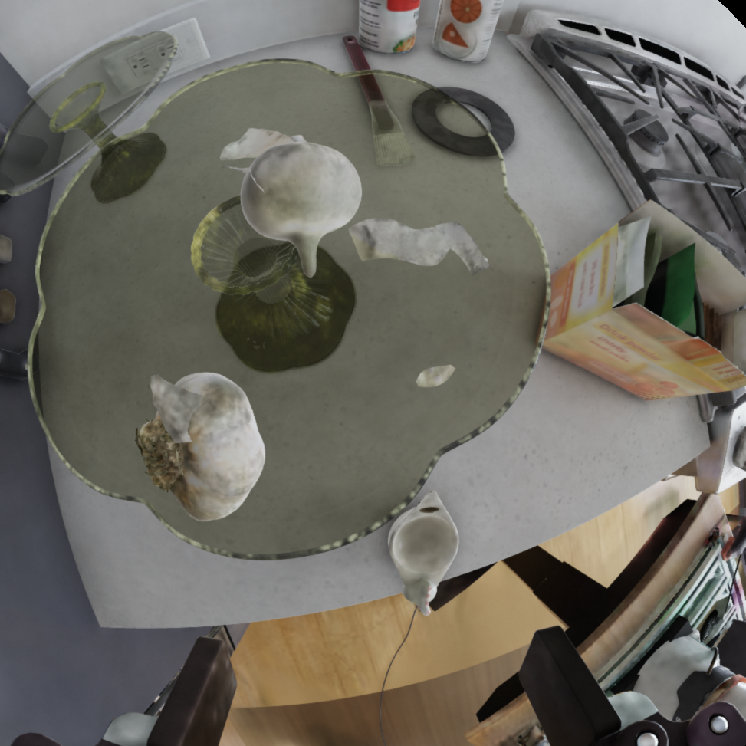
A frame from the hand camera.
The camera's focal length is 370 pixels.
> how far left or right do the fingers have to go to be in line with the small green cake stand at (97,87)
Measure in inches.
left by 9.4 inches
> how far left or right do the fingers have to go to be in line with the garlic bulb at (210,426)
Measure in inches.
left by 2.2 inches
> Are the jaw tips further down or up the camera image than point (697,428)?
down
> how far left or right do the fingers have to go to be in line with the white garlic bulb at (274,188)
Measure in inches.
left by 1.5 inches
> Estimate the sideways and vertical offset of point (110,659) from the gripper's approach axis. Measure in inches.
left by 10.0 inches, down by 8.8 inches
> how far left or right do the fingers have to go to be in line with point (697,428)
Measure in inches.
right by 14.1 inches
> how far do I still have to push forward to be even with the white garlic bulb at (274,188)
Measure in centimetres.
5.8 centimetres
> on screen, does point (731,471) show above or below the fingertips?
above
